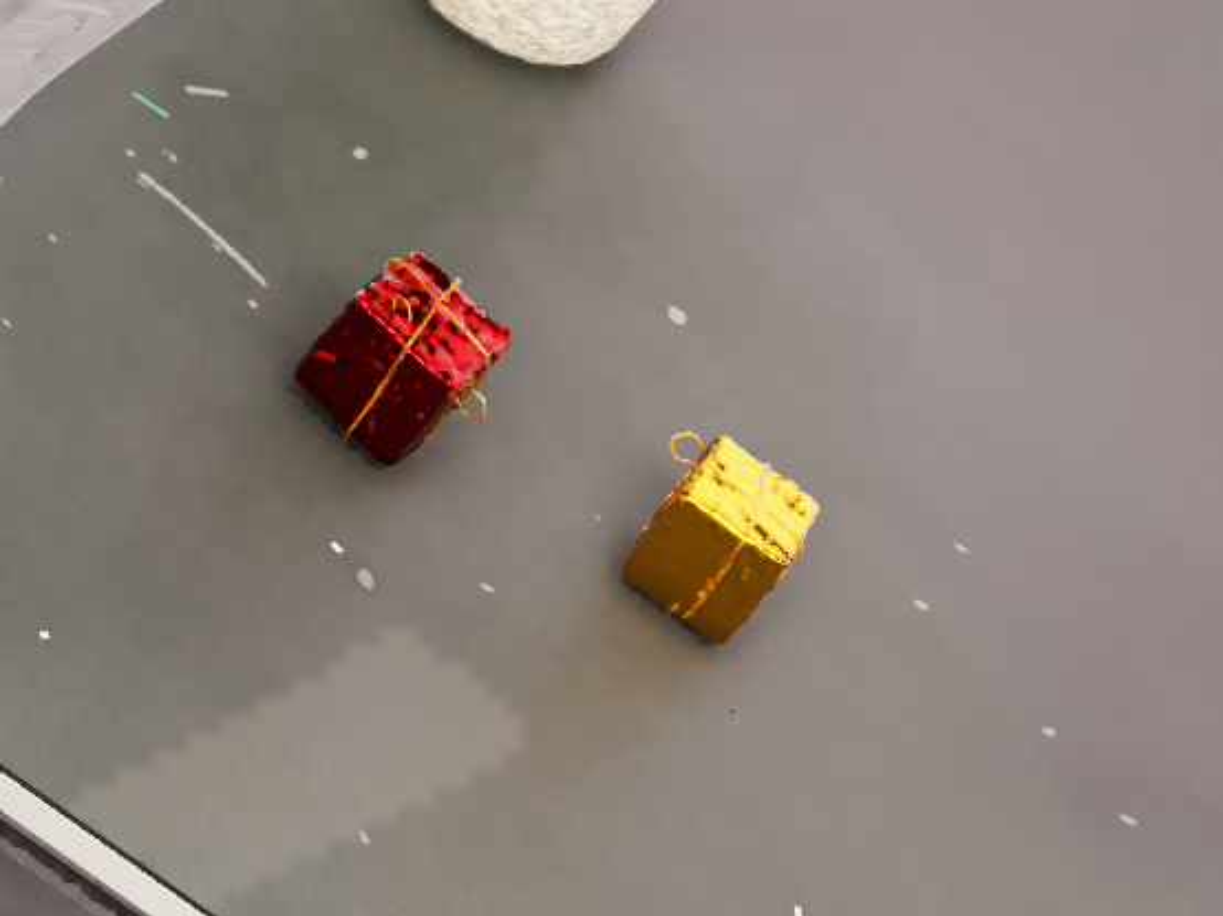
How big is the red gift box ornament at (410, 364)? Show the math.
True span ≈ 4.5 cm
Endpoints: (346, 429), (473, 302)
Apparent span = √((473 − 346)² + (429 − 302)²) = 180 px
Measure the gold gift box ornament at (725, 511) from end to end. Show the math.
True span ≈ 4.4 cm
Endpoints: (666, 606), (758, 461)
Apparent span = √((758 − 666)² + (606 − 461)²) = 172 px
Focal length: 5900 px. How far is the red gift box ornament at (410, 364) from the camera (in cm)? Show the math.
Depth = focal length × true span ÷ apparent span = 5900 × 4.5 ÷ 180 = 147.5 cm
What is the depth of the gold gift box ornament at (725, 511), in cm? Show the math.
Depth = focal length × true span ÷ apparent span = 5900 × 4.4 ÷ 172 = 150.9 cm
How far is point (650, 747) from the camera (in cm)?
146.0
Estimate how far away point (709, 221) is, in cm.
162.8
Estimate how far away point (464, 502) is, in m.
1.49
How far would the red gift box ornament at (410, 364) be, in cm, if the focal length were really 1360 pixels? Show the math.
Depth = focal length × true span ÷ apparent span = 1360 × 4.5 ÷ 180 = 34.0 cm
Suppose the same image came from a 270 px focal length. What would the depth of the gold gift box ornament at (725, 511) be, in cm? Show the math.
Depth = focal length × true span ÷ apparent span = 270 × 4.4 ÷ 172 = 6.9 cm
